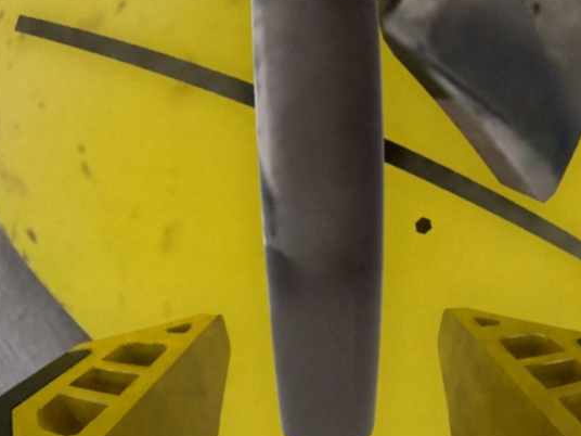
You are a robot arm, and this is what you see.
How far away does the metal pipe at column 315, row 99 sit from the point where this was shot, in inches? Roughly is fine. Just the number. 3
How far should I advance the hand so its fingertips are level with point column 501, row 215, in inches? Roughly is fine. Just the number. 1
how far point column 333, row 3 from gripper fingers
I need it in inches. Roughly is fine. Just the number. 3
